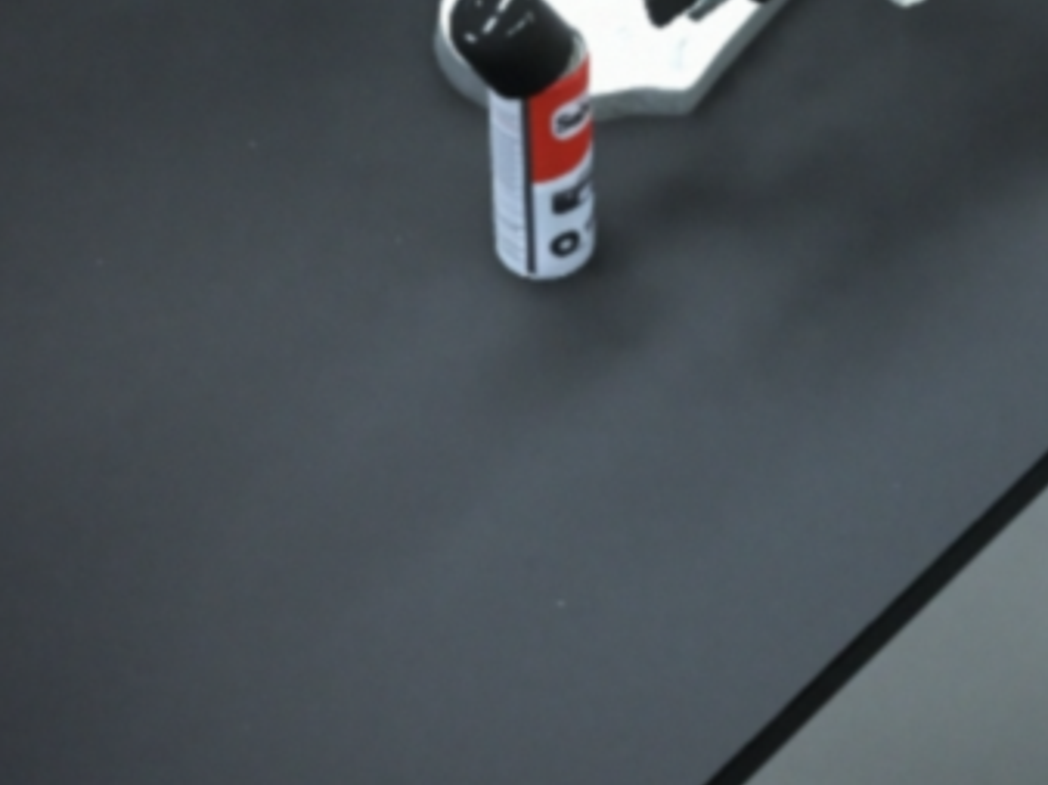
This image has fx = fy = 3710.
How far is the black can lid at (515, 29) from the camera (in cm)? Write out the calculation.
Physical size ≈ 5.1 cm
Edge pixels: (474, 71), (545, 0)
Size in the image = sqrt((545 - 474)^2 + (71 - 0)^2) = 100 px
Depth = focal length * physical size / size in the image = 3710 * 5.1 / 100 = 189.2 cm
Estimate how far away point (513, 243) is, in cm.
197.4
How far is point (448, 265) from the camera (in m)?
1.995
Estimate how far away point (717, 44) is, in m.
2.101
